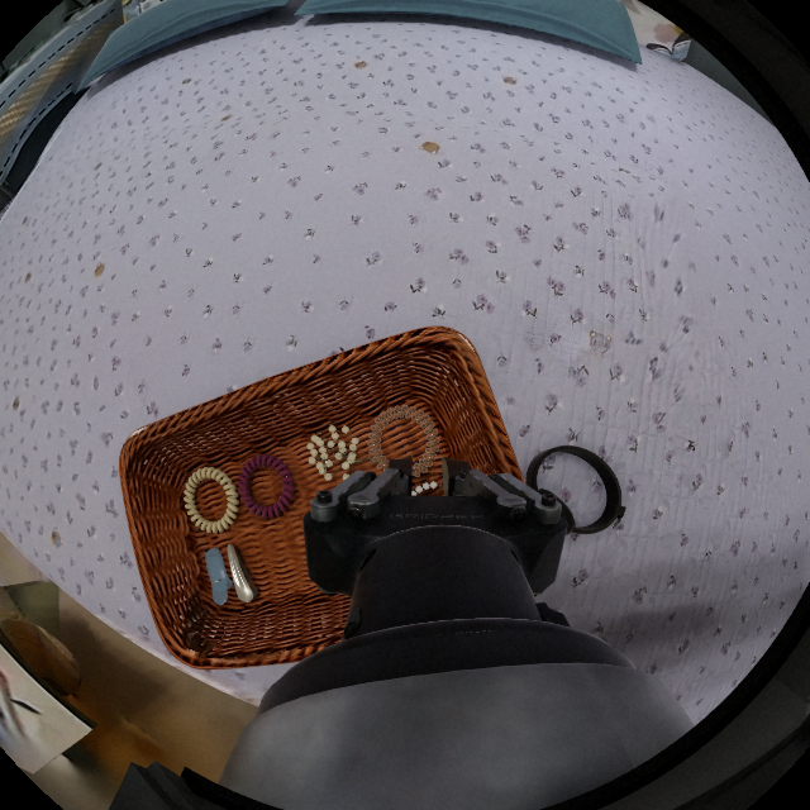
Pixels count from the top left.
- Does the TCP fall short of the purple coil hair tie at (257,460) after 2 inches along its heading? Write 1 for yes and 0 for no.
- 0
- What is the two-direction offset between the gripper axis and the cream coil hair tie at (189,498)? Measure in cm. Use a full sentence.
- To line the gripper up with the cream coil hair tie at (189,498) in its own frame, it should move 20.1 centimetres left and 5.0 centimetres down.
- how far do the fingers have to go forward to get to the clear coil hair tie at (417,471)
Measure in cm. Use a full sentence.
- For the fingertips to be even with the clear coil hair tie at (417,471), the arm must advance 2.8 centimetres.
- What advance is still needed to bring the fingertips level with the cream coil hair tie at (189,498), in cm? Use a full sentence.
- Depth-wise, along the approach, the cream coil hair tie at (189,498) lies in front of the fingers by 2.3 centimetres.
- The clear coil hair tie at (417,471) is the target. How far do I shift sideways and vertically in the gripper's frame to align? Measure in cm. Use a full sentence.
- Aligning the claw with the clear coil hair tie at (417,471) in gripper coordinates takes 0.6 centimetres left and 1.8 centimetres down.
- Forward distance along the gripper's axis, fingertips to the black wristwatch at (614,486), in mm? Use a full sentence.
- Depth-wise, along the approach, the black wristwatch at (614,486) lies in front of the fingers by 14 millimetres.
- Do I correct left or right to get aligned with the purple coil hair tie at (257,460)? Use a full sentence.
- To reach the purple coil hair tie at (257,460), the hand has to go left.
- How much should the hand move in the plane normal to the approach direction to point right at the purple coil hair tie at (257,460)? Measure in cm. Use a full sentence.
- The alignment correction needed for the purple coil hair tie at (257,460) in the gripper's own frame is 13.2 centimetres left and 1.3 centimetres down.
